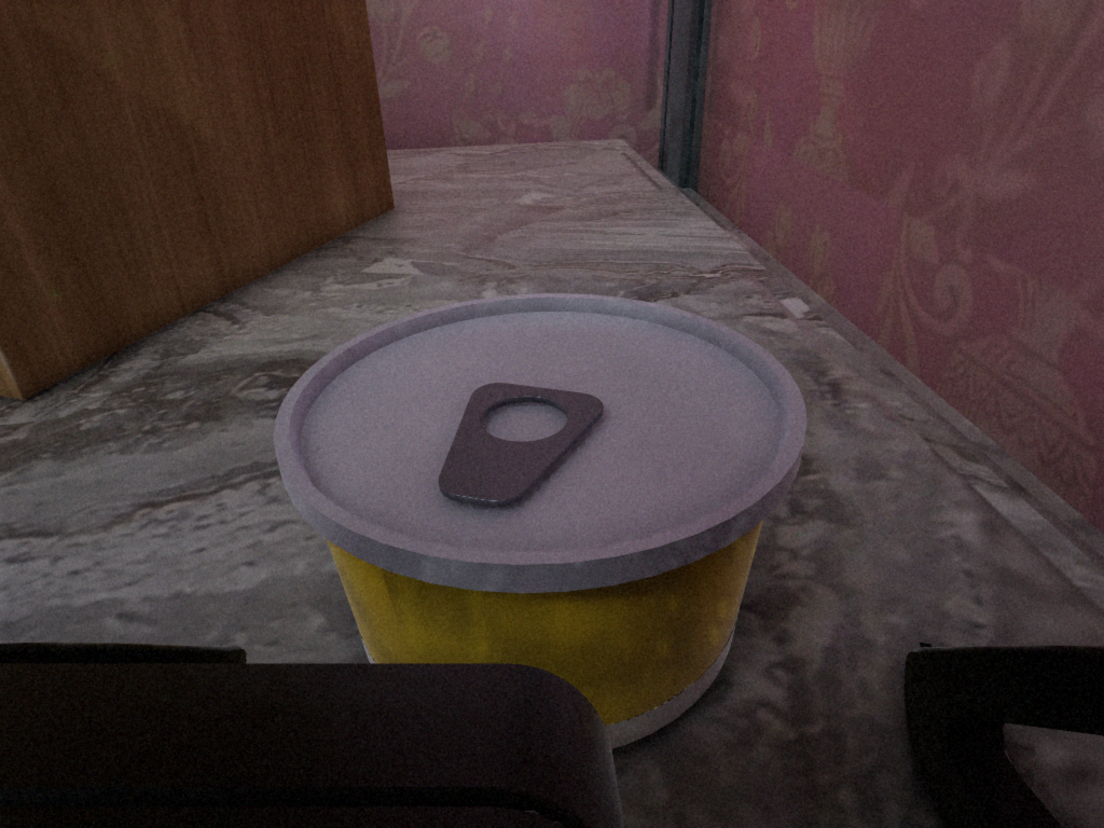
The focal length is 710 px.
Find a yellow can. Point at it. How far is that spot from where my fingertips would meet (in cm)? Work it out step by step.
Where the fingertips would meet: at (568, 680), depth ≈ 10.3 cm
Yellow can: at (613, 493), depth ≈ 8.7 cm
Ahead = object depth − fingertip depth = 8.7 − 10.3 = -1.6 cm
Right of the fingertips ≈ 0.5 cm
Down from the fingertips ≈ -2.9 cm
Distance = √(ahead² + right² + down²) = √((-1.6)² + 0.5² + (-2.9)²) = 3.3 cm
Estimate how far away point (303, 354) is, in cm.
21.7
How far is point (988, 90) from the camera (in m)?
0.237
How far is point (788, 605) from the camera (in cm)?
12.5
